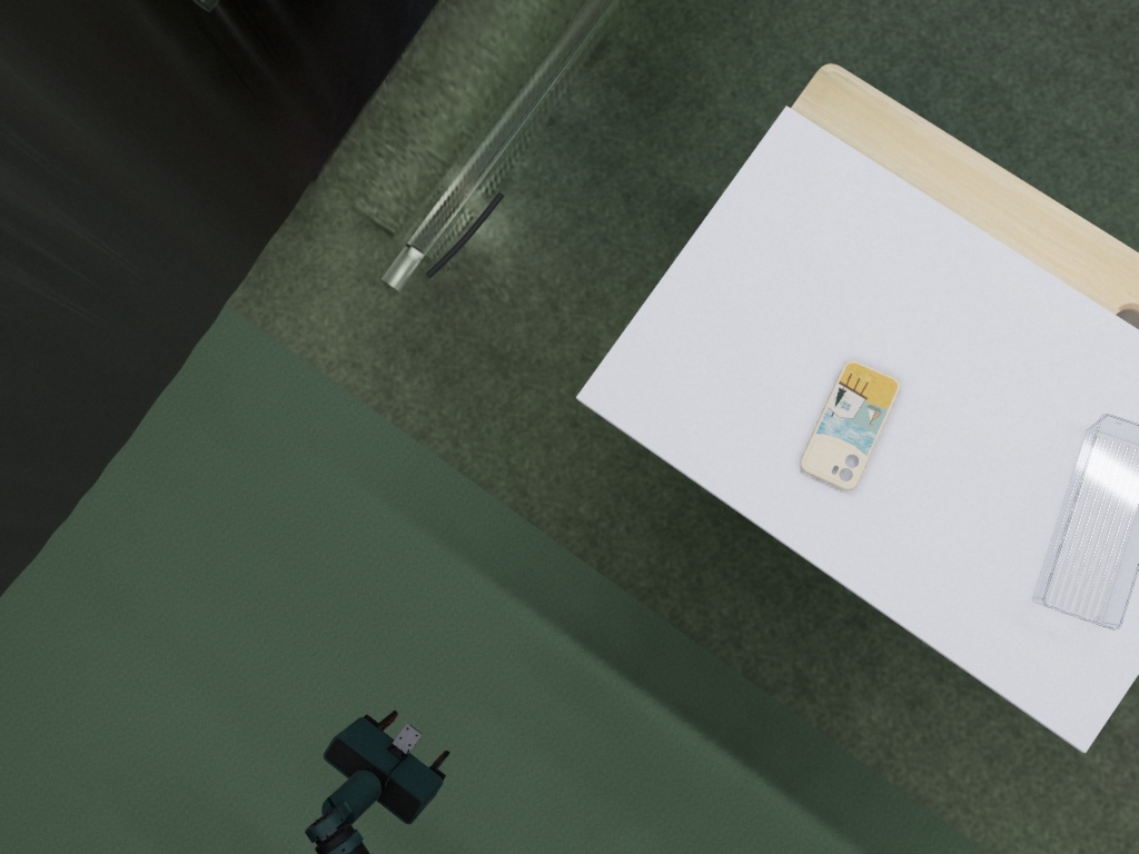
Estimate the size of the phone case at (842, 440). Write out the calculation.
Physical size ≈ 16.5 cm
Endpoints: (825, 481), (874, 369)
Size in the image = sqrt((874 - 825)^2 + (481 - 369)^2) = 122 px
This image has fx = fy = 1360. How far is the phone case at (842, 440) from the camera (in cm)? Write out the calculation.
Depth = focal length * physical size / size in the image = 1360 * 16.5 / 122 = 183.9 cm
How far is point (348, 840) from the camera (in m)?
1.704
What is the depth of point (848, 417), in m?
1.801
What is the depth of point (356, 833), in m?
1.719
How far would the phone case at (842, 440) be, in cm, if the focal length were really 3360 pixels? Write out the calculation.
Depth = focal length * physical size / size in the image = 3360 * 16.5 / 122 = 454.4 cm
